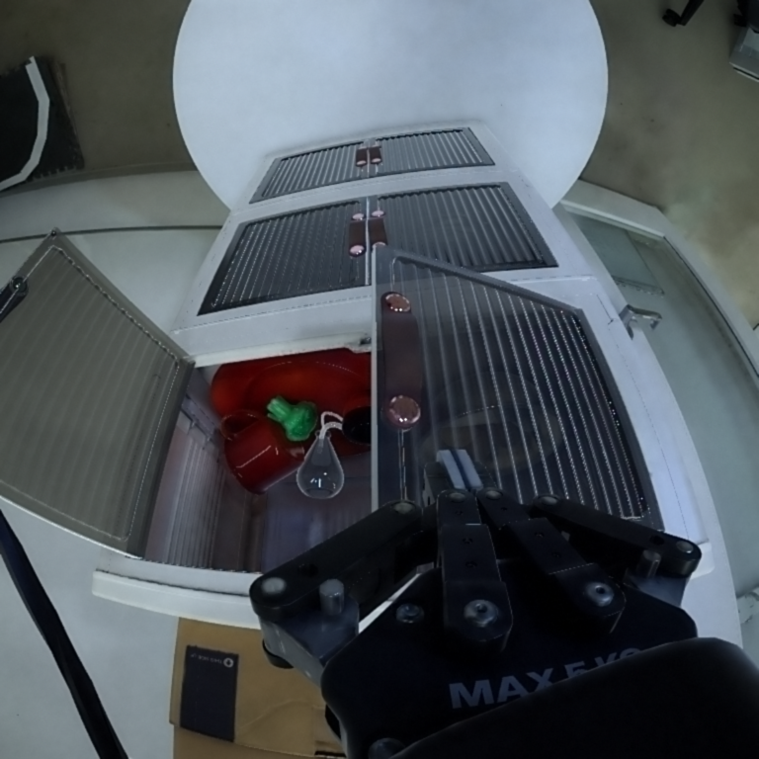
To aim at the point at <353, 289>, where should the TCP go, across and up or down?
4.7 cm to the left, 7.9 cm up.
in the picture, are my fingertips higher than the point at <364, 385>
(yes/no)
No.
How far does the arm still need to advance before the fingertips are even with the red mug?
26.0 cm.
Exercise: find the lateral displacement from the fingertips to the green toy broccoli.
11.7 cm to the left.
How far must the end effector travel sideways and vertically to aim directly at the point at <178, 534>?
24.5 cm to the left, 17.1 cm down.
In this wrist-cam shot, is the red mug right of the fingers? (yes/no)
No.
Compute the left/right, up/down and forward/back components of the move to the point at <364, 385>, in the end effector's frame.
3.8 cm to the left, 3.3 cm down, 29.4 cm forward.
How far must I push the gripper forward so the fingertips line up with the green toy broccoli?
27.7 cm.
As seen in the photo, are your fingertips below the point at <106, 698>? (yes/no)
No.
